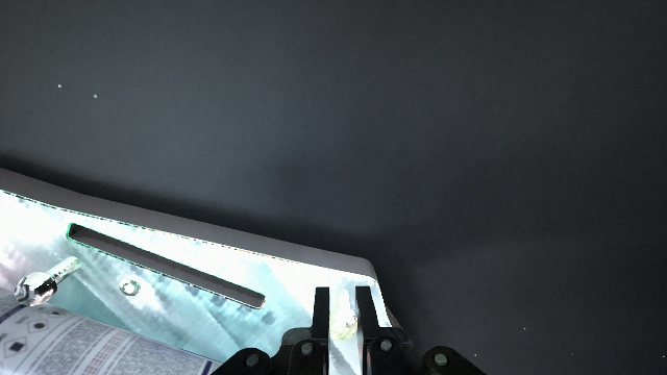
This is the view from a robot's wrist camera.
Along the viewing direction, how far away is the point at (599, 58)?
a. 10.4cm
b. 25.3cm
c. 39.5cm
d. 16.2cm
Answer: d
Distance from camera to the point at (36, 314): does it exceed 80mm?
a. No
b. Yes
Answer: b
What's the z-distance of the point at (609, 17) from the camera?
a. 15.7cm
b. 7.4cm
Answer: a
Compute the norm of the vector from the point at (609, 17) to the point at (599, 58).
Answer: 1.8cm
